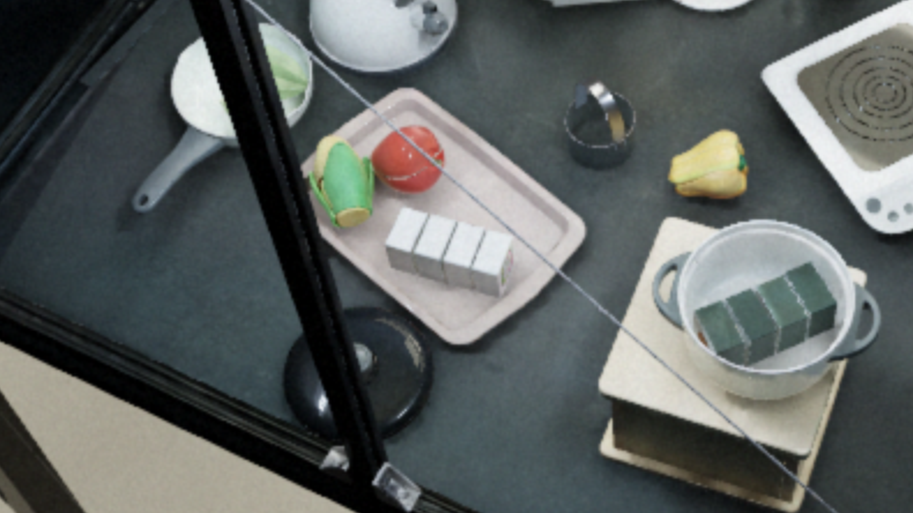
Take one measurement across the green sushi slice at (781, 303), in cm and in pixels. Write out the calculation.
True size ≈ 4.9 cm
Opposite edges: (774, 280), (796, 346)
Apparent size = √((796 − 774)² + (346 − 280)²) = 70 px
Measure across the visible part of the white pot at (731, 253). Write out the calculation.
True size ≈ 12.0 cm
Opposite edges: (691, 354), (841, 256)
Apparent size = √((841 − 691)² + (354 − 256)²) = 179 px
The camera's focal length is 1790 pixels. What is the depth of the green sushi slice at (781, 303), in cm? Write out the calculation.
Depth = focal length × true size ÷ apparent size = 1790 × 4.9 ÷ 70 = 125.3 cm
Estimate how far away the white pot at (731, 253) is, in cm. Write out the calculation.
Depth = focal length × true size ÷ apparent size = 1790 × 12.0 ÷ 179 = 120.0 cm
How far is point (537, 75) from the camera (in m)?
1.503
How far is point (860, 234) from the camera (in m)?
1.401
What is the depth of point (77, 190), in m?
1.474
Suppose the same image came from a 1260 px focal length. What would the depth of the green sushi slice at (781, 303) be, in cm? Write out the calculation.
Depth = focal length × true size ÷ apparent size = 1260 × 4.9 ÷ 70 = 88.2 cm
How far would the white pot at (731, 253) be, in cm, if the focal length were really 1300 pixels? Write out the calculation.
Depth = focal length × true size ÷ apparent size = 1300 × 12.0 ÷ 179 = 87.2 cm
